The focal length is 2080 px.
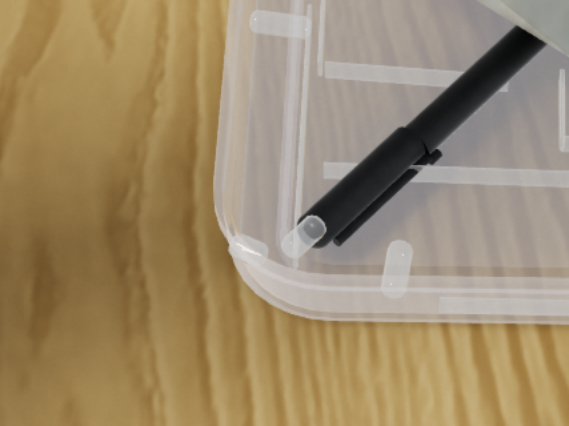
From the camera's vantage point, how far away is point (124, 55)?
23.01 inches

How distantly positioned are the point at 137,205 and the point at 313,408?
7.9 centimetres

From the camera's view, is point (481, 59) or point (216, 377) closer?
point (216, 377)

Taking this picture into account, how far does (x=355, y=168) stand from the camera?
0.535 metres

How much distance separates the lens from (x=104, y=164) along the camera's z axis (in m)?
0.560

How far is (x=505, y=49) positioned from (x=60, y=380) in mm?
149

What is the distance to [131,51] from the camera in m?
0.585

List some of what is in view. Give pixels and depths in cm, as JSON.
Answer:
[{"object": "pen", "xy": [459, 97], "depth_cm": 54.8}]

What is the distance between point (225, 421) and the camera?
0.509 meters

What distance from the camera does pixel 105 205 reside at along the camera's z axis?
55.2 centimetres

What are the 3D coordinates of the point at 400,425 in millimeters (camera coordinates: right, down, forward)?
(28, 52, 507)

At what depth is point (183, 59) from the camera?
0.583 meters

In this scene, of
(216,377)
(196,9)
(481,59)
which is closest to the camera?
(216,377)

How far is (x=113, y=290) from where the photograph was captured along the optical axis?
1.753 feet

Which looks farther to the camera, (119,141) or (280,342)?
(119,141)

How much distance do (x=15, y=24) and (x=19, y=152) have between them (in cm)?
4.8

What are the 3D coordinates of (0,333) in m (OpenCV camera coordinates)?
(-0.072, 0.031, 0.527)

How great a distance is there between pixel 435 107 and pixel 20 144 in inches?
4.45
